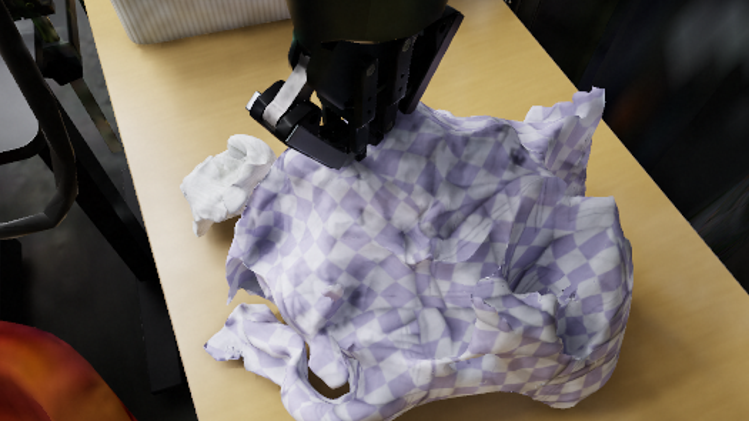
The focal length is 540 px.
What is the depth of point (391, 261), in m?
0.33
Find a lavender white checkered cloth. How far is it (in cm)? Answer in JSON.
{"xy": [470, 283], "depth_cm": 31.5}
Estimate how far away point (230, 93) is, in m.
0.57
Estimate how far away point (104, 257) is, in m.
1.33
